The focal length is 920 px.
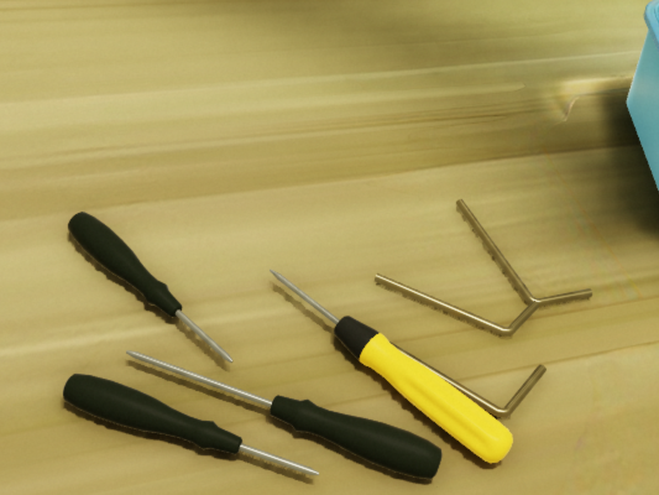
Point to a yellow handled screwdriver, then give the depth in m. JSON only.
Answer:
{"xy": [404, 379], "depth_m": 0.407}

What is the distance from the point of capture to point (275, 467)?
1.257 feet

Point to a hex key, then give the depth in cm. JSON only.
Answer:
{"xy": [380, 280], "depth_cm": 46.0}

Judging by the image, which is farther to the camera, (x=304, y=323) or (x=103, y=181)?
(x=103, y=181)

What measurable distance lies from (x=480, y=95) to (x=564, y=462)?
0.878 ft

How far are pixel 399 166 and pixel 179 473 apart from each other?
23.1 centimetres

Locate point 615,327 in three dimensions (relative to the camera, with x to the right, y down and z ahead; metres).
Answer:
(0.145, 0.041, 0.466)

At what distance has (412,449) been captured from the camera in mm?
380

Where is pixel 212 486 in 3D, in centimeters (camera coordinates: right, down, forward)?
(-4.7, 9.7, 37.3)

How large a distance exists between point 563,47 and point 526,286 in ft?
0.809

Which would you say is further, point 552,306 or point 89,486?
point 552,306

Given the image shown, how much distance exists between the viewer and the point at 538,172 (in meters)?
0.544

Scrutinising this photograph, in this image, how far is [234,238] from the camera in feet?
1.546

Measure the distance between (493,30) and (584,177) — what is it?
0.155m

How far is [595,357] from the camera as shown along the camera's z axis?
1.476 feet

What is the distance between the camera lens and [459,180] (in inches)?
20.83

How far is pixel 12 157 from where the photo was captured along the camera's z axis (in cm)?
48.9

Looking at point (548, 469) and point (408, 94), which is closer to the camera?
point (548, 469)

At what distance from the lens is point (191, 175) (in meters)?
0.499

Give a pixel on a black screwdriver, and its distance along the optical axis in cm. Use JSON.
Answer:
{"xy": [120, 256], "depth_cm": 43.4}
